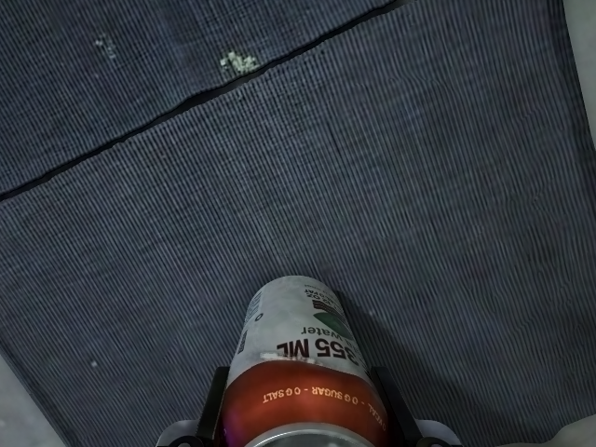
What distance separates point <38, 370> from point <569, 198>? Measure in inches. Leave out the unit. -> 16.1
What's the depth to point <229, 255>? Measure in inches. Leave out the unit. -> 8.3
please estimate depth for point <467, 331>
Measure in inches. Leave out the unit. -> 9.1
Length of the straight line joining point <513, 174> and point <561, 212>? Measure in inches. Leave out the unit. -> 1.8
How far away from the viewer does point <561, 212> sit? Measure in inches. Leave out the unit. -> 8.6
I need the actual distance from point <229, 255> to point <381, 326>, not the on-screen one. Measure in inches. Leave out the unit. -> 4.9
please estimate depth for point <381, 326>
Measure in inches. Leave out the unit. -> 9.0
